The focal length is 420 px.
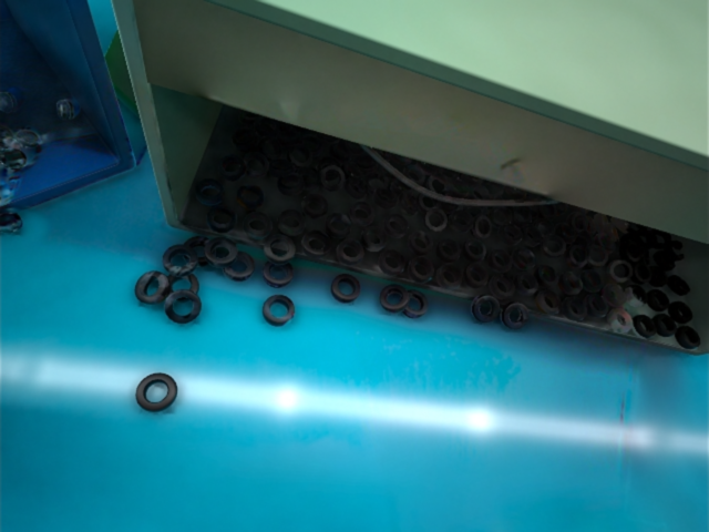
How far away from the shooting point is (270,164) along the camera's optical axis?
1.726ft

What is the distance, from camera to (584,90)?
293 millimetres

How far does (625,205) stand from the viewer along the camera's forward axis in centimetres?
36.0

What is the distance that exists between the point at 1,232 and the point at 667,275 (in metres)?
0.885

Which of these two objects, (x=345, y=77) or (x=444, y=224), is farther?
(x=444, y=224)

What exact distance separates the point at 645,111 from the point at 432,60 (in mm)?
166

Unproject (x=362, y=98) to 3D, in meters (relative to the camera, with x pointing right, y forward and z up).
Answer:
(0.006, 0.298, 0.119)

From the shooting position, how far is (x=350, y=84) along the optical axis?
0.289 m

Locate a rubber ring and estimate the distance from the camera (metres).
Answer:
[604,308], 0.577 metres

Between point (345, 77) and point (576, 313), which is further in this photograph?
point (576, 313)

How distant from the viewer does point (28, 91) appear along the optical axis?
50.6 cm

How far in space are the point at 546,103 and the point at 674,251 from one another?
55.8 centimetres

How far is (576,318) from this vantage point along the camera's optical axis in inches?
21.90

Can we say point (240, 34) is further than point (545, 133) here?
No

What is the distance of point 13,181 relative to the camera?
1.467 feet

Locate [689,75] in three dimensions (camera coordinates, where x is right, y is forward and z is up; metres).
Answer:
(0.278, 0.348, 0.158)

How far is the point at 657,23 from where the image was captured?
0.379 metres
